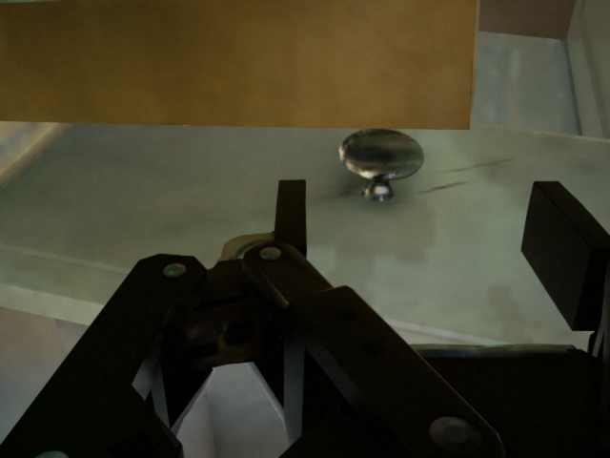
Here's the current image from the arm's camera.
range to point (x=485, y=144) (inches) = 10.4
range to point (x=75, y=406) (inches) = 3.4
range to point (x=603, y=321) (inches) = 4.3
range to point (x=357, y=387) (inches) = 3.3
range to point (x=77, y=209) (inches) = 8.9
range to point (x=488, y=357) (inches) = 4.0
